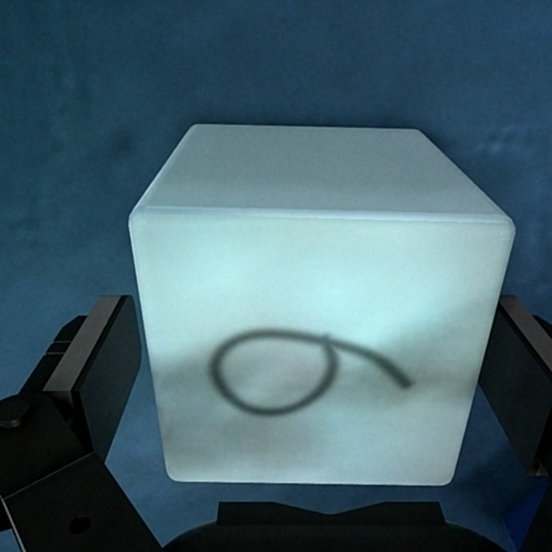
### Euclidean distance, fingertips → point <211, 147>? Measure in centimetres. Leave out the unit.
4.8

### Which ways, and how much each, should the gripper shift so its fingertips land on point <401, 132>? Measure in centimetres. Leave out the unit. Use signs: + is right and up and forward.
(2.8, 4.0, 3.3)

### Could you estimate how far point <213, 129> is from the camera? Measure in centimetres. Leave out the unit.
14.1

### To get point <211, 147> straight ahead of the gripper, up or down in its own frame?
up

